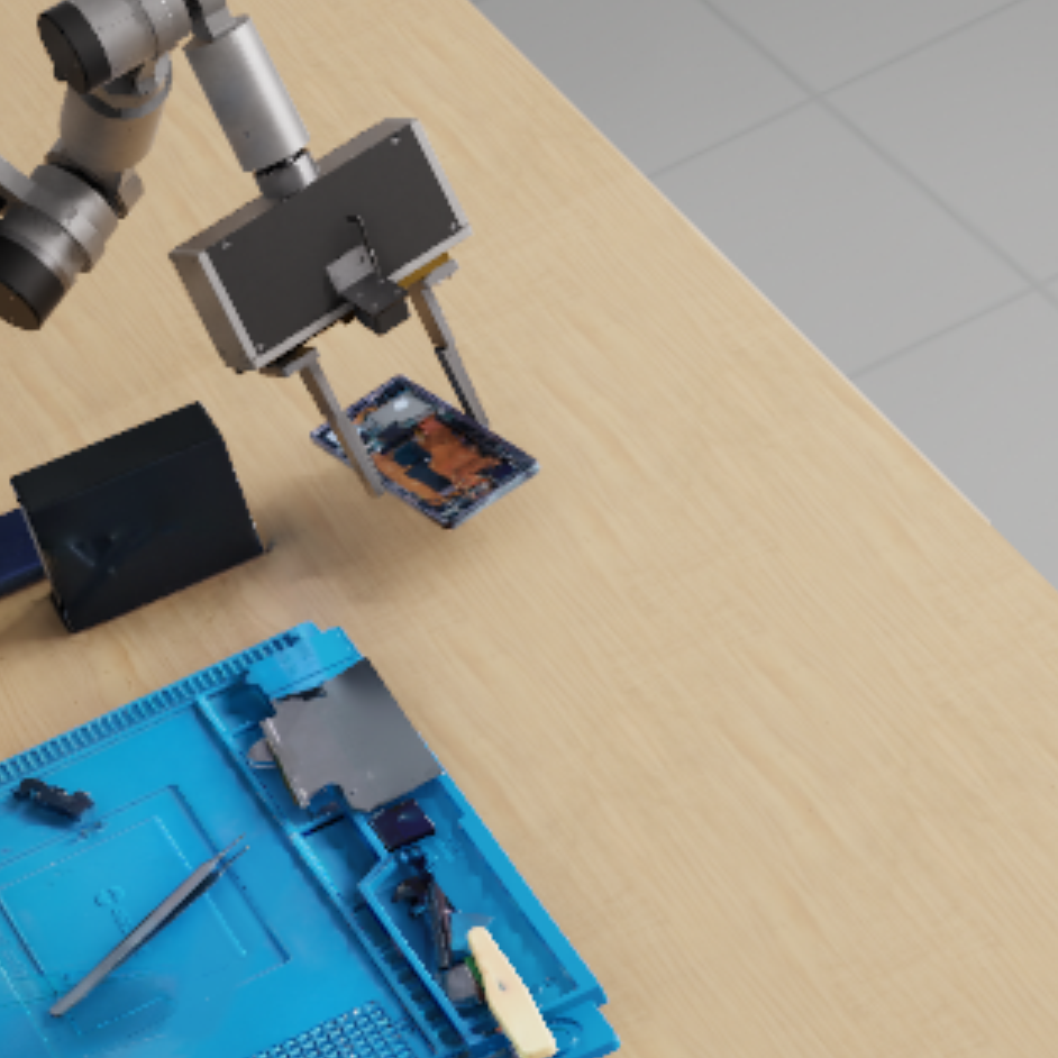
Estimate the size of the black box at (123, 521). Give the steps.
Physical size ≈ 12.3 cm
Edges: (40, 555), (235, 476)
Size in pixels = √((235 − 40)² + (555 − 476)²) = 210 px
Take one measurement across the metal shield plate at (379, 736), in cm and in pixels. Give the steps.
Physical size ≈ 7.9 cm
Edges: (279, 777), (404, 712)
Size in pixels = √((404 − 279)² + (777 − 712)²) = 141 px
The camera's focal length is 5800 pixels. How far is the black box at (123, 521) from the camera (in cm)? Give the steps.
Depth = focal length × physical size / size in pixels = 5800 × 12.3 / 210 = 339.7 cm
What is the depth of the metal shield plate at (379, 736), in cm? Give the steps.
Depth = focal length × physical size / size in pixels = 5800 × 7.9 / 141 = 325.0 cm
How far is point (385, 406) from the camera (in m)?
3.45
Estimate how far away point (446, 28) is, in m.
3.85
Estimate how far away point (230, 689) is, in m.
3.32
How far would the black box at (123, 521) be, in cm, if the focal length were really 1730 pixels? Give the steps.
Depth = focal length × physical size / size in pixels = 1730 × 12.3 / 210 = 101.3 cm
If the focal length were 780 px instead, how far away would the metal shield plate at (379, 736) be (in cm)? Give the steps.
Depth = focal length × physical size / size in pixels = 780 × 7.9 / 141 = 43.7 cm
